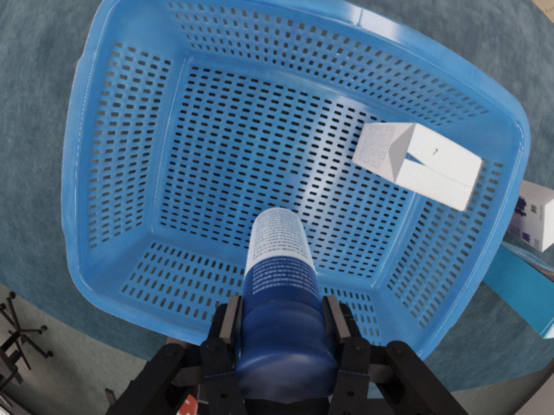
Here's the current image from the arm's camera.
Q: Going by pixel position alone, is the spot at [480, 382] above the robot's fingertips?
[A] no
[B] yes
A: A
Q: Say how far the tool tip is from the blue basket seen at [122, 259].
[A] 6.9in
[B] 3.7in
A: A
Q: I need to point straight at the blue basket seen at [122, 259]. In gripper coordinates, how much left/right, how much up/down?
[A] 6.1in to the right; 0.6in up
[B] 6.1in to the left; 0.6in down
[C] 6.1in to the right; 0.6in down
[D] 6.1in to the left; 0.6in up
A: B
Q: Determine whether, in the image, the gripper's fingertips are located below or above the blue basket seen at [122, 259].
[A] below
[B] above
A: A
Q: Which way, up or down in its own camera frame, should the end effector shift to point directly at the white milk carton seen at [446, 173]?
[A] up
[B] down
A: A
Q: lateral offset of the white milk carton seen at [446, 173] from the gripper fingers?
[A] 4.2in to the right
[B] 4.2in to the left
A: A
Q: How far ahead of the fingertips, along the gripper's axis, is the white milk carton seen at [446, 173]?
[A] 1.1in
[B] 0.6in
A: A
